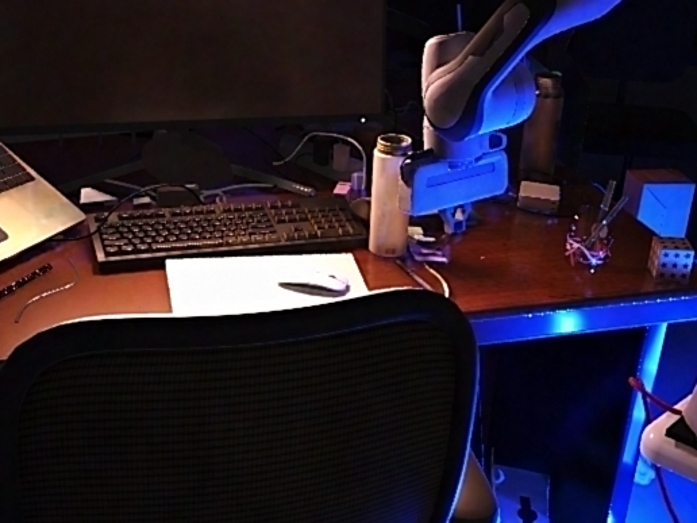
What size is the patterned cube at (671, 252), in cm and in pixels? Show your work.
True span ≈ 7.7 cm
Opposite edges: (671, 236), (671, 281)
Span in pixels = 281 - 236 = 45 px
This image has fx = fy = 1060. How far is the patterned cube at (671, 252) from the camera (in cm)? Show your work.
Depth = focal length · true span / span in pixels = 1060 · 7.7 / 45 = 181.4 cm
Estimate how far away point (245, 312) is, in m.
0.85
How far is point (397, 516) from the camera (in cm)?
112.3
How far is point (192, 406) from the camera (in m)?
0.89
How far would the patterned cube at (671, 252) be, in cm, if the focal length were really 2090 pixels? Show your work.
Depth = focal length · true span / span in pixels = 2090 · 7.7 / 45 = 357.6 cm
